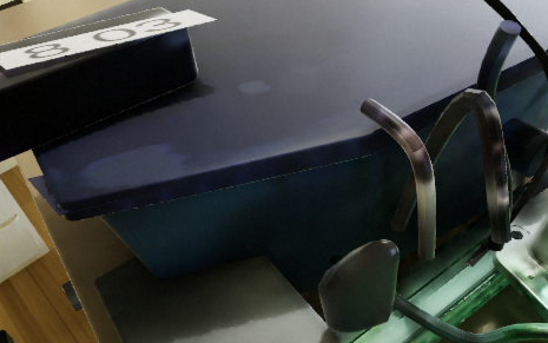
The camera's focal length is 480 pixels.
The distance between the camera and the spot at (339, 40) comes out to 35.7 cm.
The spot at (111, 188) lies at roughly 26.4 cm from the camera.
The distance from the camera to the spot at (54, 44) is 30.7 cm.
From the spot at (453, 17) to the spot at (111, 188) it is 27.5 cm.
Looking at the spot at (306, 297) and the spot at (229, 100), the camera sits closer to the spot at (229, 100).
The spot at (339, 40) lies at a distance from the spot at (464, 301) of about 20.5 cm.
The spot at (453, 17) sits 36.1 cm from the camera.
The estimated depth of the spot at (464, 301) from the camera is 32.6 cm.
